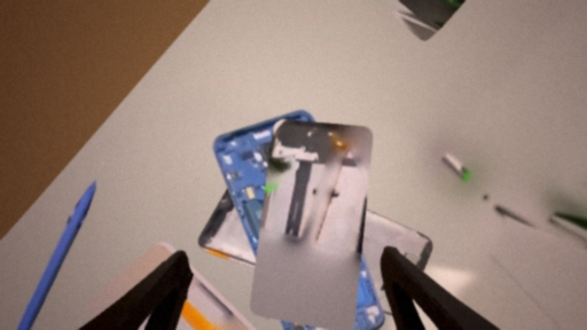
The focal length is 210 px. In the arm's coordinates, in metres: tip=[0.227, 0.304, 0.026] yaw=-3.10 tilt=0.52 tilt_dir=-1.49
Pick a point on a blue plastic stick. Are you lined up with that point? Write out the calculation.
Blue plastic stick: pixel (34, 303)
Spot straight below the gripper: (288, 226)
Offset right in the picture ≈ -0.201 m
Offset up in the picture ≈ -0.065 m
Picture right, in the arm's axes = (cos(yaw), sin(yaw)) = (cos(-3.10), sin(-3.10)) = (-0.999, -0.042)
Picture up, in the arm's axes = (-sin(yaw), cos(yaw)) = (0.042, -0.999)
Move = offset right · picture right + offset up · picture up = -0.201 · (-0.999, -0.042) + (-0.065) · (0.042, -0.999) = (0.198, 0.073) m
Goal = tip + move = (0.227, 0.304) + (0.198, 0.073) = (0.425, 0.377) m
Distance to move = √(0.198² + 0.073²) = 0.211 m
Lined up (within 0.02 m)? 0.211 ≥ 0.02, so no
